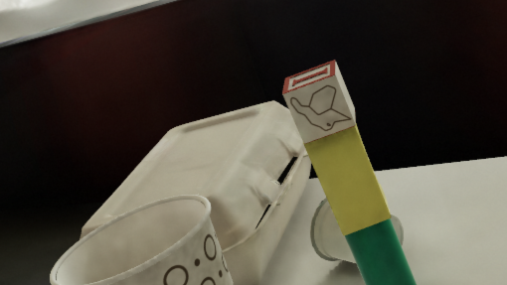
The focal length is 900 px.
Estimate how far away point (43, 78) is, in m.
1.792
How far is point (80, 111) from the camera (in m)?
1.771
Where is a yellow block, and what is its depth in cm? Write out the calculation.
Position in the image: (359, 191)
Edge pixels: (323, 190), (373, 170)
Size in the image = √((373 − 323)² + (190 − 170)²) = 54 px
True size ≈ 3.0 cm
Depth = focal length × true size / size in the image = 900 × 3.0 / 54 = 50.0 cm
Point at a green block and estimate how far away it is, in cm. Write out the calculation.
Position in the image: (375, 243)
Edge pixels: (362, 278), (406, 260)
Size in the image = √((406 − 362)² + (278 − 260)²) = 48 px
True size ≈ 2.8 cm
Depth = focal length × true size / size in the image = 900 × 2.8 / 48 = 52.5 cm
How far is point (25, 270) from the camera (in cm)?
163.7
